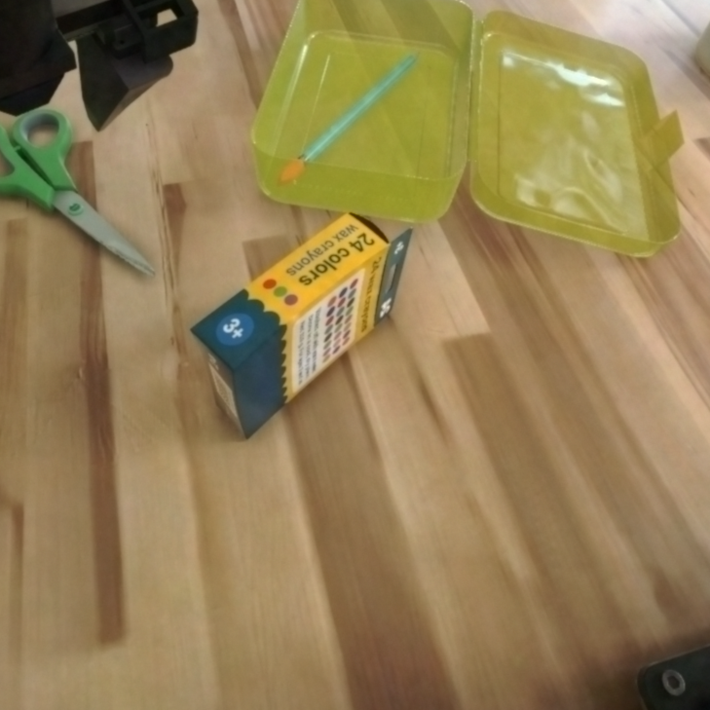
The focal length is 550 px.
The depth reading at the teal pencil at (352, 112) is 410 millimetres.
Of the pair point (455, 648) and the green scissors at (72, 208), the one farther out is the green scissors at (72, 208).
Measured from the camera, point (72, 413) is 281 millimetres away.
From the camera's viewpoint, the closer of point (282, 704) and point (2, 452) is point (282, 704).
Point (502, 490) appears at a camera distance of 279 millimetres.
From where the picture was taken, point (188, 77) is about 436 millimetres away.
